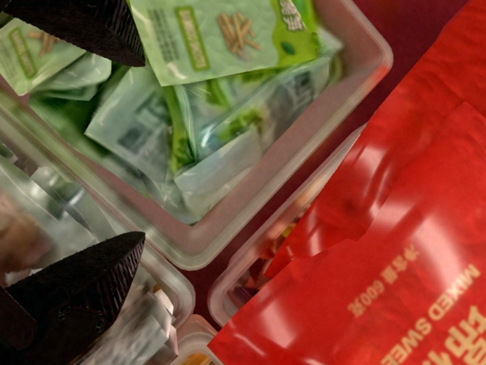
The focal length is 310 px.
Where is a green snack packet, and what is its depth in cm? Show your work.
Location: (264, 102)
Edges: (255, 72), (269, 142)
Size in pixels = sqrt((269 - 255)^2 + (142 - 72)^2) = 71 px
Real size: about 7.7 cm
Depth = focal length * real size / size in pixels = 310 * 7.7 / 71 = 33.6 cm
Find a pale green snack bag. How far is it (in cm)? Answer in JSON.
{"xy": [187, 25], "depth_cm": 27.2}
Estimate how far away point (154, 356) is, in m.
0.207
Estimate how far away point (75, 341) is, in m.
0.113
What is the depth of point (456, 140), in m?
0.257
